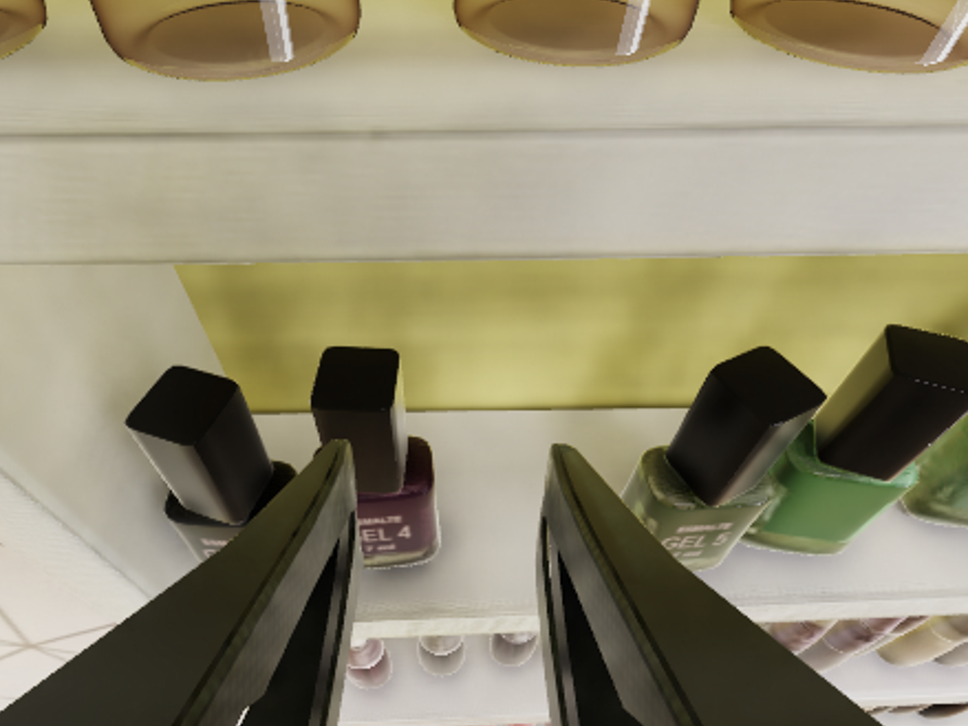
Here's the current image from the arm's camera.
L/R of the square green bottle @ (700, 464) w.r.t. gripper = Right
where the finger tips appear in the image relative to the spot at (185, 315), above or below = Below
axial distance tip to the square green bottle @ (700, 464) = 27 millimetres
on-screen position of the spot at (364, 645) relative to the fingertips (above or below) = Below
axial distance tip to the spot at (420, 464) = 34 millimetres
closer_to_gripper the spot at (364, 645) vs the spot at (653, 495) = The spot at (653, 495)
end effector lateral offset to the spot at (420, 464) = Left: 7 millimetres
